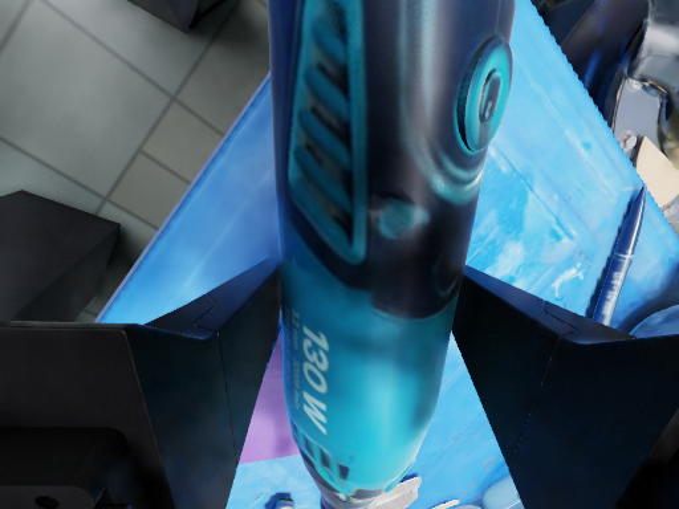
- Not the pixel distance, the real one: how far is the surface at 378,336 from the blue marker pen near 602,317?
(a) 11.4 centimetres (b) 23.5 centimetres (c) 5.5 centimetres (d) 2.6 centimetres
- b
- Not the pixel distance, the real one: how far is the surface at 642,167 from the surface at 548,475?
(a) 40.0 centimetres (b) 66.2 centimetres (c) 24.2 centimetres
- a
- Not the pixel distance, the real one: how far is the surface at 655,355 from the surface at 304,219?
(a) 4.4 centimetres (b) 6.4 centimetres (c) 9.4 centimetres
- b
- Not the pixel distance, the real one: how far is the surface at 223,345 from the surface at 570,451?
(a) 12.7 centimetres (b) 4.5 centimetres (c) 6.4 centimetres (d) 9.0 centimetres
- c
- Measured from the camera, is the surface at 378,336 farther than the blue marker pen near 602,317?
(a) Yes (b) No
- b
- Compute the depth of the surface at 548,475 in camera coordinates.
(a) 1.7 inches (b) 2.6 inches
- b
